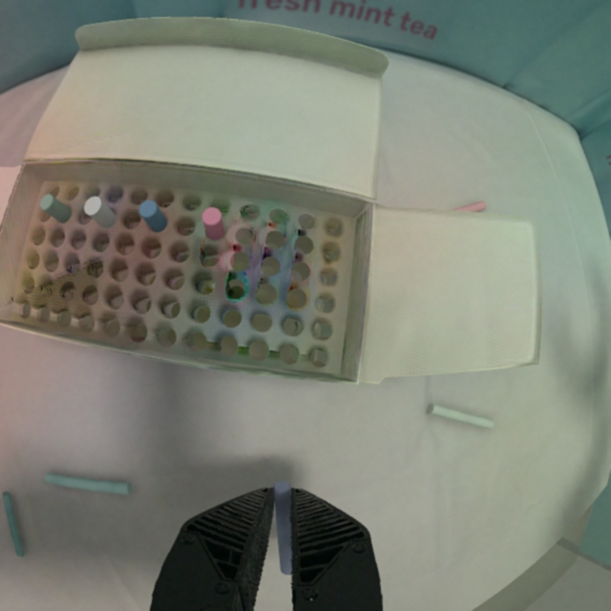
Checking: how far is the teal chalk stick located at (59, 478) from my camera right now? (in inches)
The estimated depth of the teal chalk stick located at (59, 478) from the camera is 5.5 in.
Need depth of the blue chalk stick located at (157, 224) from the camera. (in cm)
From the lens, the blue chalk stick located at (157, 224) is about 11.7 cm away.
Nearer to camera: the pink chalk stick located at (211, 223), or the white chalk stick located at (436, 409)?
In the depth comparison of the pink chalk stick located at (211, 223) and the white chalk stick located at (436, 409), the closer one is the pink chalk stick.
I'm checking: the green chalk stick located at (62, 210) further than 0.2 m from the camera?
No
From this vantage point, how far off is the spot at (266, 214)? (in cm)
Relative to the camera, the spot at (266, 214) sits at a depth of 13.5 cm.
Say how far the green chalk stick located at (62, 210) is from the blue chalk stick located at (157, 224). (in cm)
As the crow flies, the green chalk stick located at (62, 210) to the blue chalk stick located at (157, 224) is 5.3 cm.
